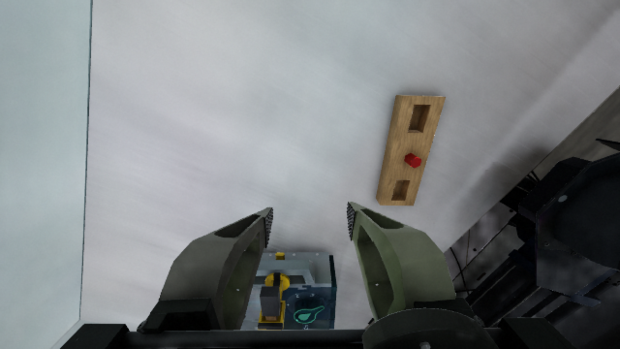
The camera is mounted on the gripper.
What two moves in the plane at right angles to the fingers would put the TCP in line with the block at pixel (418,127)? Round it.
right 0.18 m; up 0.03 m
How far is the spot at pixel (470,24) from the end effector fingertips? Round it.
about 0.35 m
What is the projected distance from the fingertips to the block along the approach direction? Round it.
about 0.19 m
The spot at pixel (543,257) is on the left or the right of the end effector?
right
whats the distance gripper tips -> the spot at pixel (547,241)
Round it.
about 0.39 m
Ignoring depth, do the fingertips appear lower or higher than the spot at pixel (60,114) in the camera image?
lower
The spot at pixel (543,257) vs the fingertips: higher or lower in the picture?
lower
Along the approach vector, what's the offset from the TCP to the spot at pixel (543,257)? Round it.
about 0.10 m
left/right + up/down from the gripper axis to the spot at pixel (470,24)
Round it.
right 0.22 m; up 0.17 m
